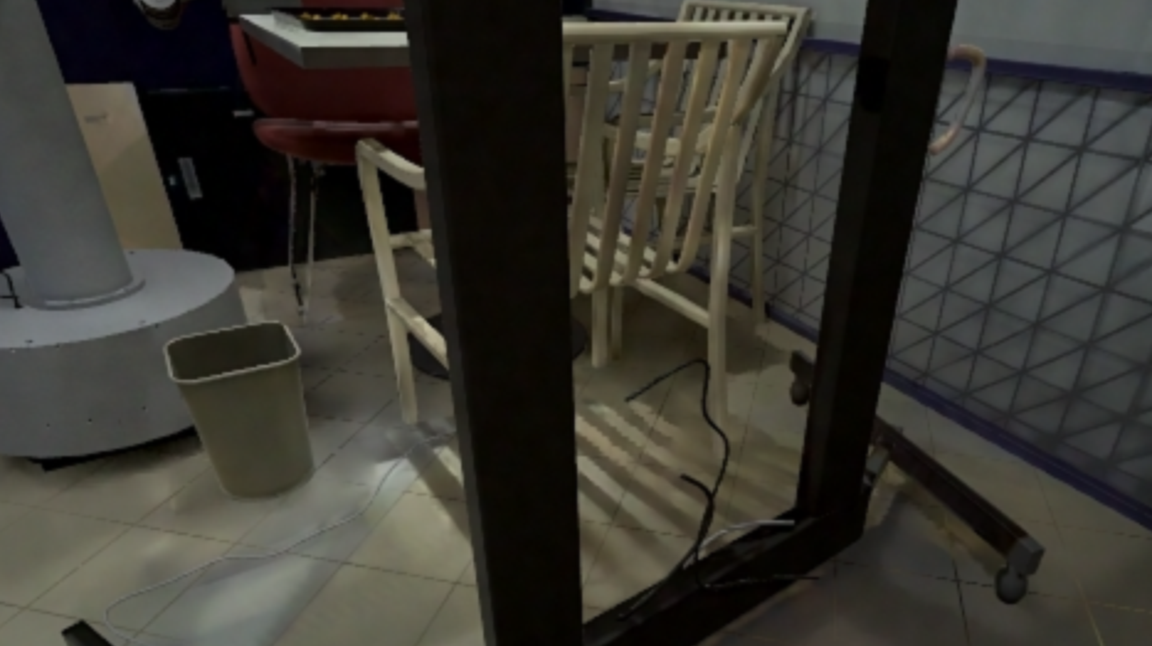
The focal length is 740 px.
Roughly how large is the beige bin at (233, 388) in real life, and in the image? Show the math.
True span ≈ 32.1 cm
Edge pixels: (227, 328), (259, 500)
Span in the image = √((259 − 227)² + (500 − 328)²) = 175 px
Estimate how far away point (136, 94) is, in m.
2.008
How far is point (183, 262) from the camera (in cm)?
159.5
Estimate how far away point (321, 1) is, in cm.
205.7
